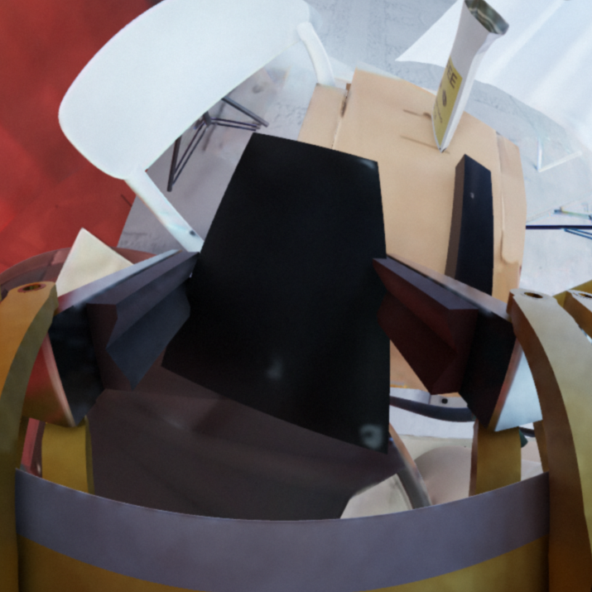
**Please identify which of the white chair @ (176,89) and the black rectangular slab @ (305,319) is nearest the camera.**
black rectangular slab

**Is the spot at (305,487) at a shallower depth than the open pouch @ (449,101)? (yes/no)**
yes

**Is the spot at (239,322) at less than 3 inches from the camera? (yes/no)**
no

